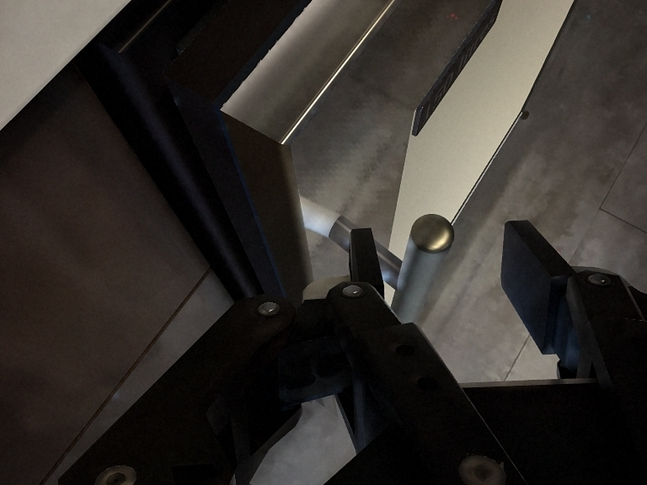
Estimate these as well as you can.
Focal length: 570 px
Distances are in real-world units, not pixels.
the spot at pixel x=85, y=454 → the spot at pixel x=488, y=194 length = 100.0 cm
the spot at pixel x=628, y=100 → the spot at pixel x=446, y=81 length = 100.1 cm
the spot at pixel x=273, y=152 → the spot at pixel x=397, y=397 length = 7.1 cm
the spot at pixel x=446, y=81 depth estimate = 25.2 cm
